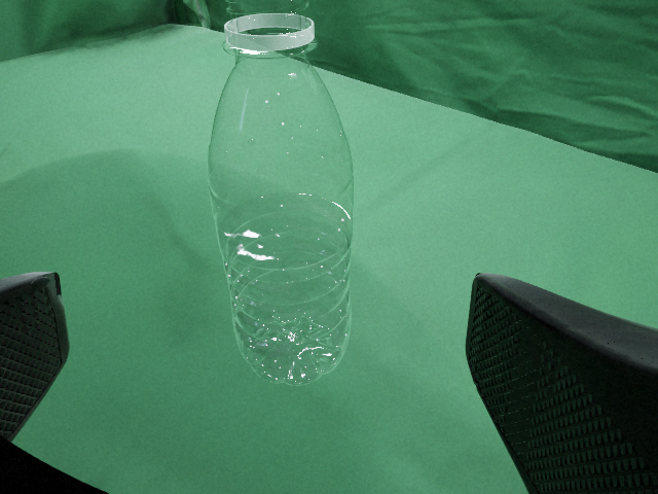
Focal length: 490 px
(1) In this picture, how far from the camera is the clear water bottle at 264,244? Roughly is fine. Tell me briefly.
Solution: The depth is 19 cm.
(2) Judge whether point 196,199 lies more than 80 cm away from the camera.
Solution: no
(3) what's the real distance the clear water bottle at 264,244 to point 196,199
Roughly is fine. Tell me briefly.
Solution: Best guess: 22 cm.
